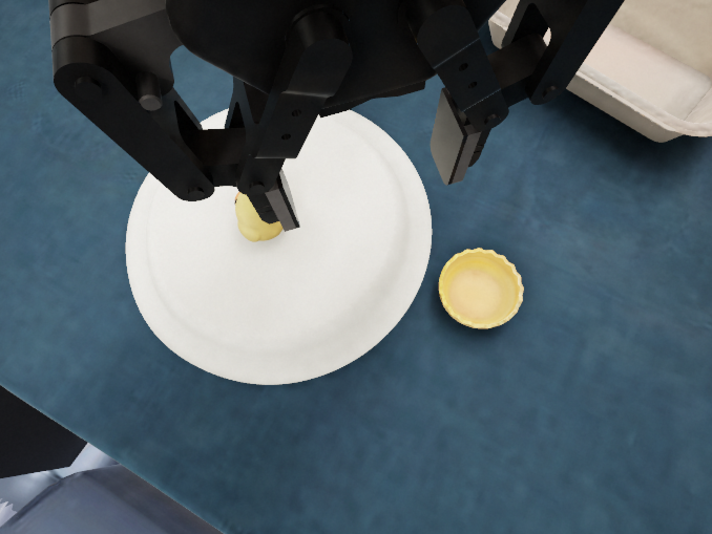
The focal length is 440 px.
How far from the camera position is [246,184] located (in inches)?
5.45

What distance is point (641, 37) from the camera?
322 mm

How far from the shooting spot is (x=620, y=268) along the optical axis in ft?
0.89

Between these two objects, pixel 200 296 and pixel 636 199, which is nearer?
pixel 200 296

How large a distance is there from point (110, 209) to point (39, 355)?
0.10 meters

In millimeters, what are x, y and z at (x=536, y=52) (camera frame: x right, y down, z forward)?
(57, -68, 139)

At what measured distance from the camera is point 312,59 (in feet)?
0.30

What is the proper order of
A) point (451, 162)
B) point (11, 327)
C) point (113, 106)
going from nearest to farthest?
point (113, 106)
point (451, 162)
point (11, 327)

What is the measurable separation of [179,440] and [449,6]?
25.2 centimetres

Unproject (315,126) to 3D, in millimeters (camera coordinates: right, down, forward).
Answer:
(-27, -95, 291)

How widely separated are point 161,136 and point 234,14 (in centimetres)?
3.8

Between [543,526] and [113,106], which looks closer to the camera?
[113,106]

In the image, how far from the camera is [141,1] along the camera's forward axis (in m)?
0.09

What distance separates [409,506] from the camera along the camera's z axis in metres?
0.23

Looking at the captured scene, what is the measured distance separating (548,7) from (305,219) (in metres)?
0.18

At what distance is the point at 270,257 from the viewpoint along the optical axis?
0.861ft

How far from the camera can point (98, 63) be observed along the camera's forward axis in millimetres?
86
